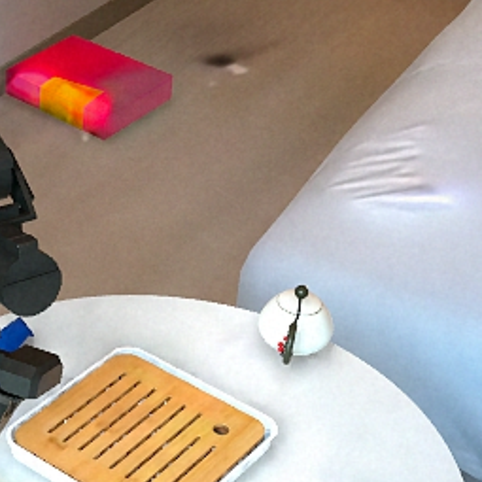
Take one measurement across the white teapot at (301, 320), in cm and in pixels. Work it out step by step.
True span ~ 7.6 cm
Edge pixels: (264, 339), (326, 308)
Span in pixels = sqrt((326 - 264)**2 + (339 - 308)**2) = 69 px
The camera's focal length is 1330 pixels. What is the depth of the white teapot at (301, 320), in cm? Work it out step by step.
Depth = focal length * true span / span in pixels = 1330 * 7.6 / 69 = 146.5 cm
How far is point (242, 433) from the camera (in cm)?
131.7
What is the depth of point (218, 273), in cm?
291.4
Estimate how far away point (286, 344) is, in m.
1.408
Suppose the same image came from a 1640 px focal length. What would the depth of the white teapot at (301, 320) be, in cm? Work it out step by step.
Depth = focal length * true span / span in pixels = 1640 * 7.6 / 69 = 180.6 cm
